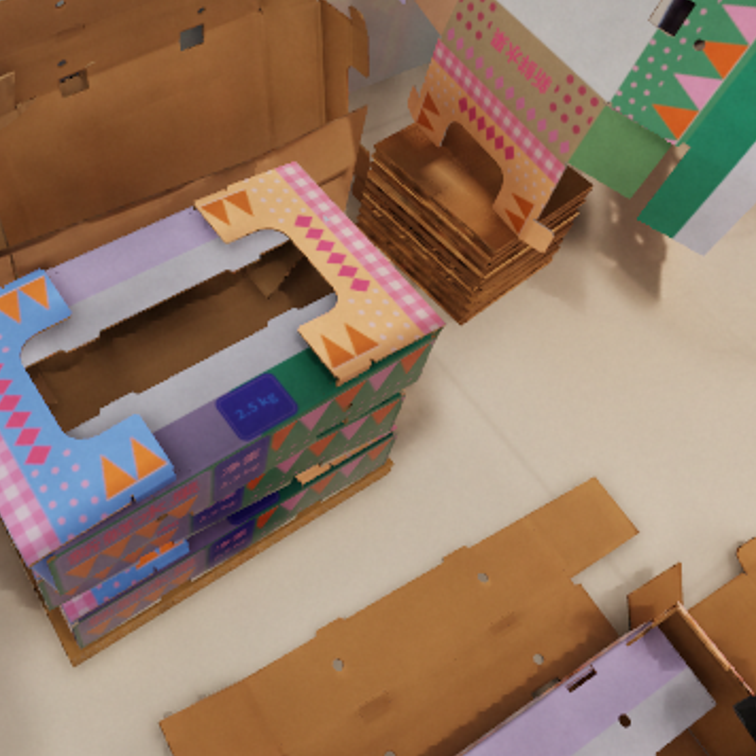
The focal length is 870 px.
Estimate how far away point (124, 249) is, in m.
0.835
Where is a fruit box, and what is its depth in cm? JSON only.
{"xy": [302, 491], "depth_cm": 91.8}
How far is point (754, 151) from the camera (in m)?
0.852
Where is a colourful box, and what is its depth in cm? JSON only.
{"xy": [168, 317], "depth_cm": 89.7}
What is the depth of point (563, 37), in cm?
93.7
